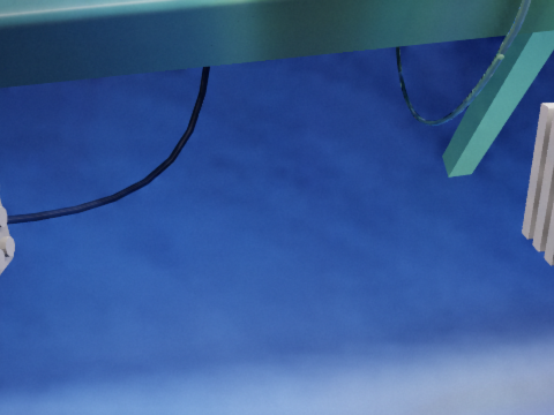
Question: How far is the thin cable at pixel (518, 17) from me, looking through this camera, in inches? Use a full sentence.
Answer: Seen from the camera, the thin cable at pixel (518, 17) lies at a depth of 8.3 inches.

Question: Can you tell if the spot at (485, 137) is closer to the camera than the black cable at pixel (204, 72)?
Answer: No

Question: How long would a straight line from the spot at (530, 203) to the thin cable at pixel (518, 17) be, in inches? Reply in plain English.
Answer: Straight-line distance, the spot at (530, 203) to the thin cable at pixel (518, 17): 5.7 inches.

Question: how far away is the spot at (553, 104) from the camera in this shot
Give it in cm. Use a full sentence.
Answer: From where the picture was taken, the spot at (553, 104) is about 8.6 centimeters away.

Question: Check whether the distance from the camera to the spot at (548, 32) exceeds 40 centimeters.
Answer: Yes

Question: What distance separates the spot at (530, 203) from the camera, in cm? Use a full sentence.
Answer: The z-distance from the camera to the spot at (530, 203) is 9.2 centimeters.

